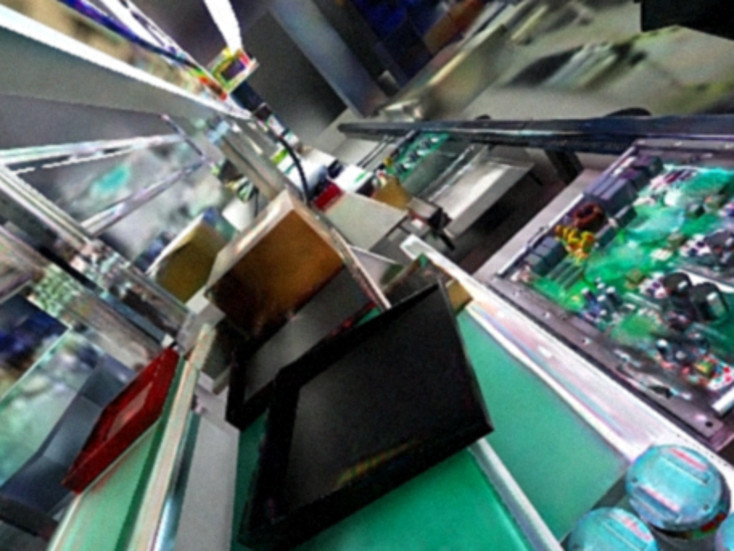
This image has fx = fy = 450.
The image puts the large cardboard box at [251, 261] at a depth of 601 mm.
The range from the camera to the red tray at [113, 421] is 755 mm.
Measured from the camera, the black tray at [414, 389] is 331 mm away.
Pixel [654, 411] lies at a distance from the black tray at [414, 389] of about 224 mm.
